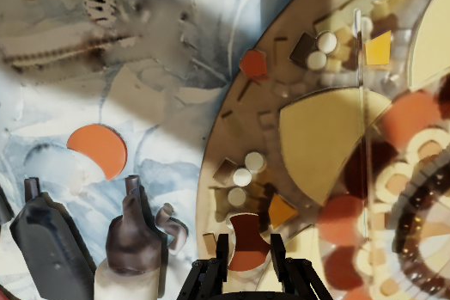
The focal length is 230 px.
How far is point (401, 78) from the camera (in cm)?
18.0
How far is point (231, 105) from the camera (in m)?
0.183
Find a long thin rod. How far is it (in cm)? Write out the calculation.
Position in the image: (364, 144)
Endpoints: (358, 8), (367, 242)
Span in pixels = √((367 - 358)² + (242 - 8)²) = 234 px
True span ≈ 18.7 cm
Depth = focal length · true span / span in pixels = 230 · 18.7 / 234 = 18.4 cm
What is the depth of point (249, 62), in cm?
17.2
